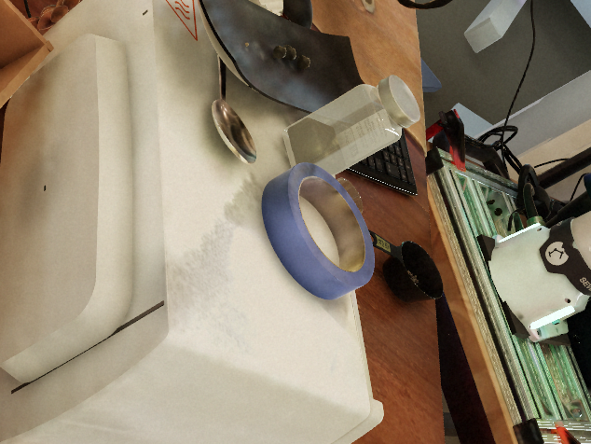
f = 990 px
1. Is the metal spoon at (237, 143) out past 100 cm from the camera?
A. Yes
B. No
B
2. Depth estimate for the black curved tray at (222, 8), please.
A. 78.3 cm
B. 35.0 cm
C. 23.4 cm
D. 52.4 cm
A
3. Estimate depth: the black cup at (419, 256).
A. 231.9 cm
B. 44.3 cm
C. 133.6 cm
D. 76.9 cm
C
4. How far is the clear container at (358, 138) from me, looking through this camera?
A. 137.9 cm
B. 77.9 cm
B
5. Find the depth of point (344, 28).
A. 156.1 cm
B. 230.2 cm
A
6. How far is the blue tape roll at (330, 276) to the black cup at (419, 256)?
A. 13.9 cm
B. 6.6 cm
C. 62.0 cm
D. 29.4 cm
C
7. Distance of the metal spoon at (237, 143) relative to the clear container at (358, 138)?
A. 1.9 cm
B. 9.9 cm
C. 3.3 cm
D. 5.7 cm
B
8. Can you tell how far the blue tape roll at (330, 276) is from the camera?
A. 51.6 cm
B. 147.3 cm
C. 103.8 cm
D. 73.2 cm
D
